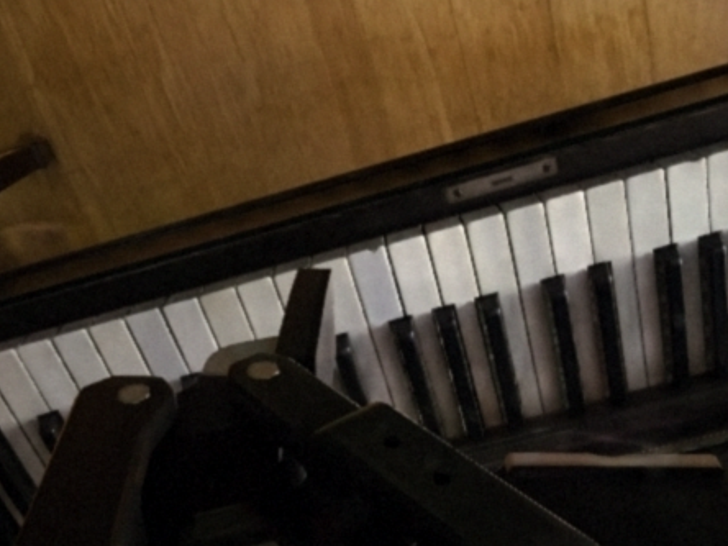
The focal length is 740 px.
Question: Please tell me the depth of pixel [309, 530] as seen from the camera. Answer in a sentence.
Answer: I'd say 0.112 metres.

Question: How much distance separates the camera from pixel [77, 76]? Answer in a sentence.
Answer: It's about 1.140 metres away.

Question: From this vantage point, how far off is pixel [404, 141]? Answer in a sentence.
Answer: It's 1.175 metres away.

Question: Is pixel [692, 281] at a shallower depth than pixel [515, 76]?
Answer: Yes.

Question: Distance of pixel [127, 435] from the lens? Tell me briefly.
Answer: Close to 0.098 metres.

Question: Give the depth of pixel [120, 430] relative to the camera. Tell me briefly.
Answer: 0.099 metres.

